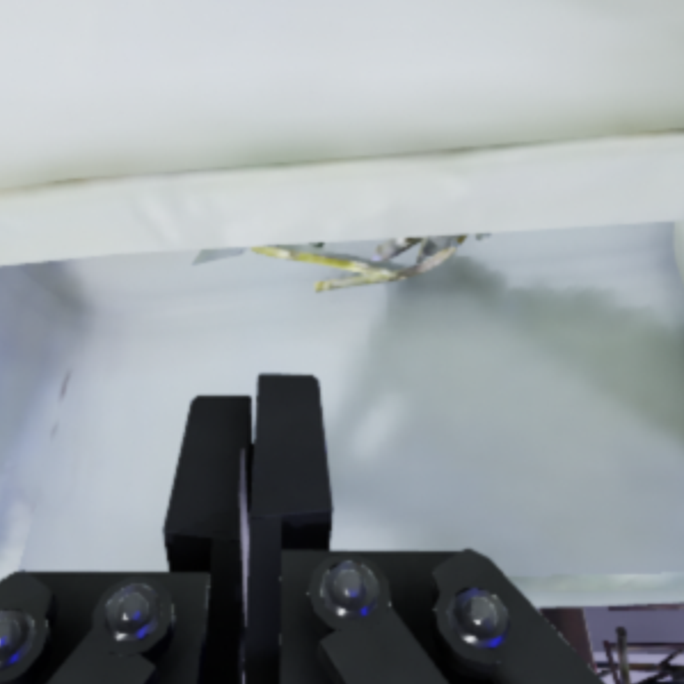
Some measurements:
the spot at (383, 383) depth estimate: 146 millimetres
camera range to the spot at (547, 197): 65 millimetres
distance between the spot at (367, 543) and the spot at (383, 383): 32 millimetres
